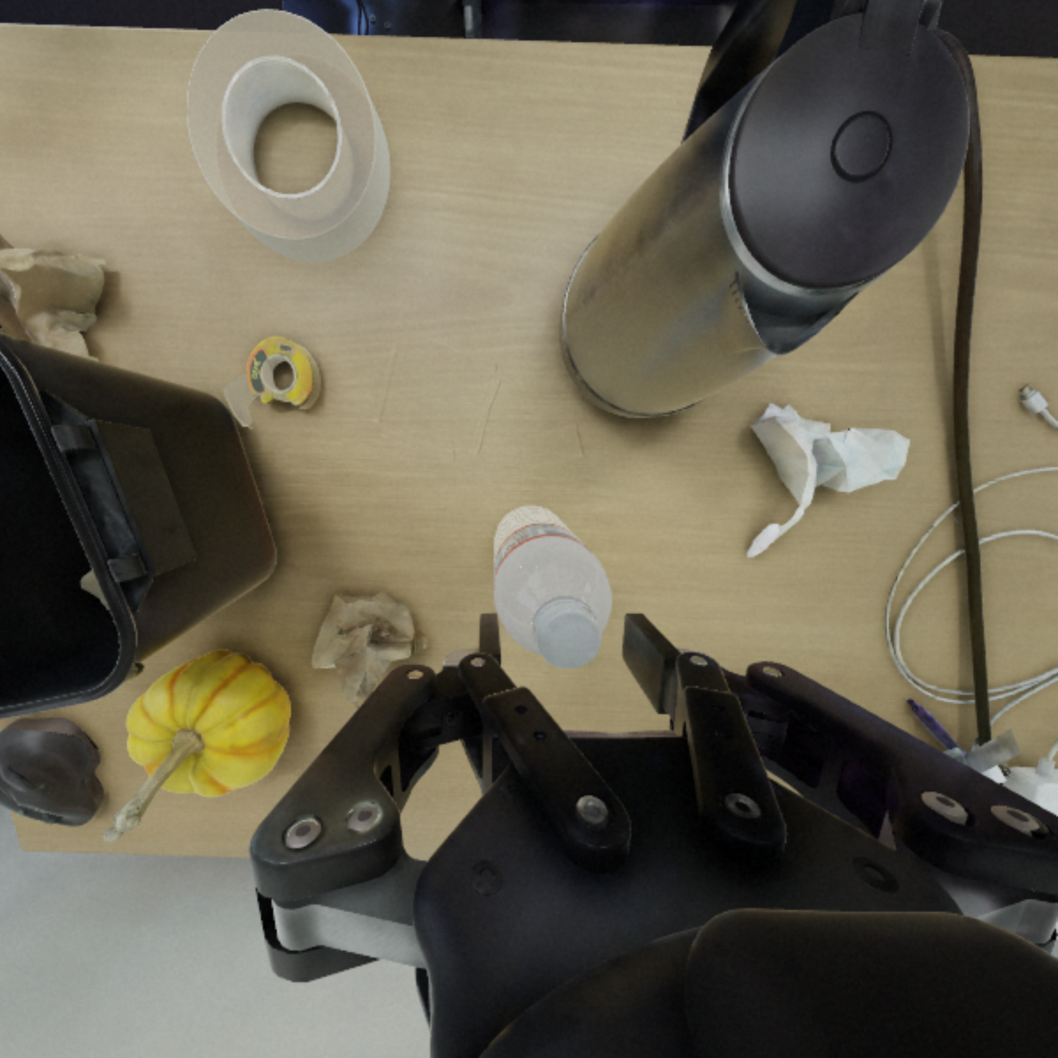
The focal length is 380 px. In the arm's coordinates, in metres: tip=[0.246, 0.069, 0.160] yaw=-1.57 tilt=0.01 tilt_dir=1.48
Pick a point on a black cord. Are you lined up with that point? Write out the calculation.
Black cord: at (968, 223)
Spot straight below the gripper: (540, 577)
Error right in the picture: about 0.312 m
Error up in the picture: about 0.235 m
Picture right, in the arm's axes = (cos(yaw), sin(yaw)) = (cos(-1.57), sin(-1.57)) = (0.001, -1.000)
Picture up, in the arm's axes = (-sin(yaw), cos(yaw)) = (1.000, 0.001)
Move = error right * picture right + error up * picture up = 0.312 * (0.001, -1.000) + 0.235 * (1.000, 0.001) = (0.235, -0.312) m
Goal = tip + move = (0.246, 0.069) + (0.235, -0.312) = (0.481, -0.243) m
Length of the move = sqrt(0.235^2 + (-0.312)^2) = 0.391 m
Lined up (within 0.02 m)? 0.391 >= 0.02, so no
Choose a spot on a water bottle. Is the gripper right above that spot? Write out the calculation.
Water bottle: at (551, 556)
Spot straight below the gripper: (540, 577)
Error right in the picture: about 0.000 m
Error up in the picture: about 0.026 m
Picture right, in the arm's axes = (cos(yaw), sin(yaw)) = (cos(-1.57), sin(-1.57)) = (0.001, -1.000)
Picture up, in the arm's axes = (-sin(yaw), cos(yaw)) = (1.000, 0.001)
Move = error right * picture right + error up * picture up = 0.000 * (0.001, -1.000) + 0.026 * (1.000, 0.001) = (0.026, 0.000) m
Goal = tip + move = (0.246, 0.069) + (0.026, 0.000) = (0.272, 0.069) m
Length of the move = sqrt(0.026^2 + 0.000^2) = 0.026 m
Lined up (within 0.02 m)? 0.026 >= 0.02, so no
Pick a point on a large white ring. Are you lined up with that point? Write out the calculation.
Large white ring: at (238, 67)
Spot straight below the gripper: (540, 577)
Error right in the picture: about -0.196 m
Error up in the picture: about 0.323 m
Picture right, in the arm's axes = (cos(yaw), sin(yaw)) = (cos(-1.57), sin(-1.57)) = (0.001, -1.000)
Picture up, in the arm's axes = (-sin(yaw), cos(yaw)) = (1.000, 0.001)
Move = error right * picture right + error up * picture up = -0.196 * (0.001, -1.000) + 0.323 * (1.000, 0.001) = (0.323, 0.196) m
Goal = tip + move = (0.246, 0.069) + (0.323, 0.196) = (0.569, 0.265) m
Length of the move = sqrt(0.323^2 + 0.196^2) = 0.378 m
Lined up (within 0.02 m)? 0.378 >= 0.02, so no
